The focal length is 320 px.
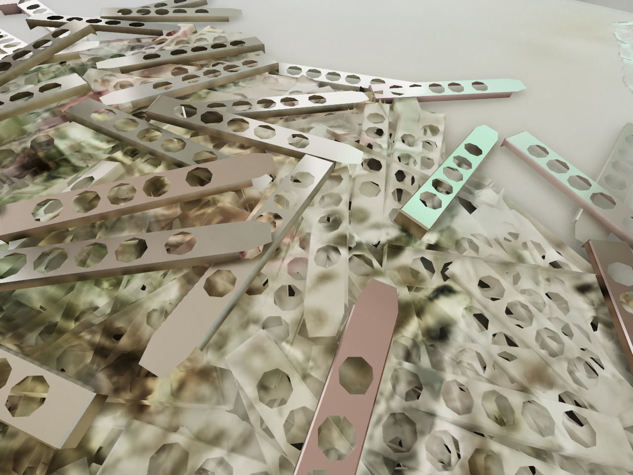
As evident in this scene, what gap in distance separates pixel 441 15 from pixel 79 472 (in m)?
0.403

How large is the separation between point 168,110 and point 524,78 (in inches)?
10.38

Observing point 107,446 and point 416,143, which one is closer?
point 107,446

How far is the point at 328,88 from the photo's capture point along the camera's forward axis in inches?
9.10

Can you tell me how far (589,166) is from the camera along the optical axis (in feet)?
0.677

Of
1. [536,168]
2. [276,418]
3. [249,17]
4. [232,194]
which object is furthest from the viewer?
[249,17]

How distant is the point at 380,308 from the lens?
0.121m

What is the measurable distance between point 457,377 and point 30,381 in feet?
0.506

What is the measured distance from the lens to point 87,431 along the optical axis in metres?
0.111

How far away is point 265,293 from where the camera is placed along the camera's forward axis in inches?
5.31

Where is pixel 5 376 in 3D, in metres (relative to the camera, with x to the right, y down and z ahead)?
(-0.116, 0.052, 0.121)

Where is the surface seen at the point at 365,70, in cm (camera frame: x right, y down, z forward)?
(3.9, -13.4, 26.1)

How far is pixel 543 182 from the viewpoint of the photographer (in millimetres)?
199

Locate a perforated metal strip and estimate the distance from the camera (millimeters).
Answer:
(351,154), 177 millimeters

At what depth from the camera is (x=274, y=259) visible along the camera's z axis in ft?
0.480

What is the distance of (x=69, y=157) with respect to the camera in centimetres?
18.5

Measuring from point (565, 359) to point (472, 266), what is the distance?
1.96 inches

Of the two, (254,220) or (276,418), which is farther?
(254,220)
